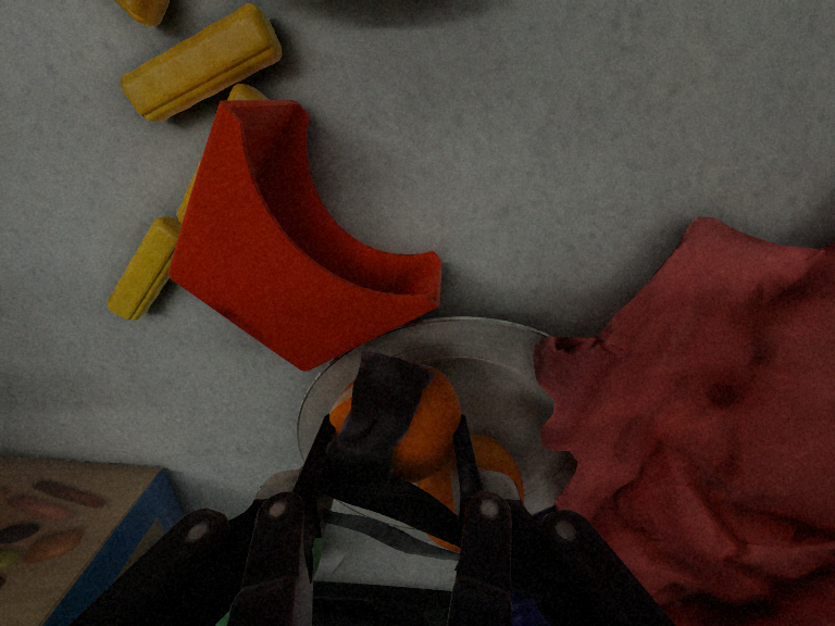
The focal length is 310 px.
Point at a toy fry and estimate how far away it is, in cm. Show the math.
Pixel: (247, 42)
Edge pixels: (130, 101), (272, 27)
Span in the image = √((272 - 130)² + (101 - 27)²) = 160 px
Actual span ≈ 4.9 cm
Depth = focal length · actual span / span in the image = 310 · 4.9 / 160 = 9.5 cm
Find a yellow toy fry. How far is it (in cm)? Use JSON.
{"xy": [144, 278], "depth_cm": 12.3}
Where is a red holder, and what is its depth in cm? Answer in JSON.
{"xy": [242, 198], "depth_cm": 8.3}
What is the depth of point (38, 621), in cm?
13.5
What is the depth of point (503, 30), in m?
0.093
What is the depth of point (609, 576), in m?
0.070
